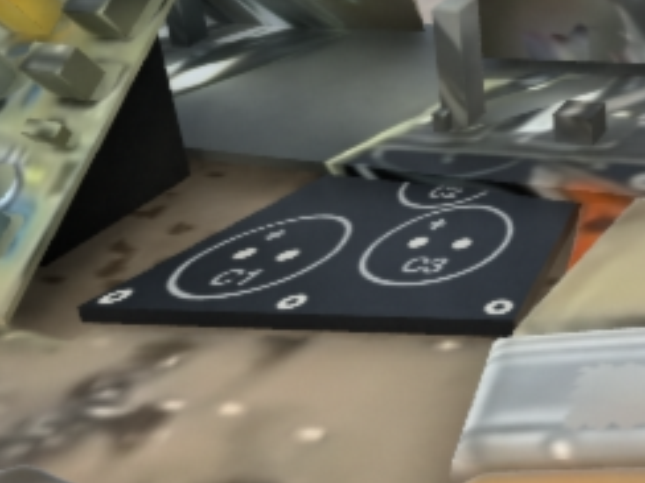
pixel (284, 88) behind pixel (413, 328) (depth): 9.1 centimeters
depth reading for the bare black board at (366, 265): 18.3 centimeters
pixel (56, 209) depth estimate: 18.5 centimeters
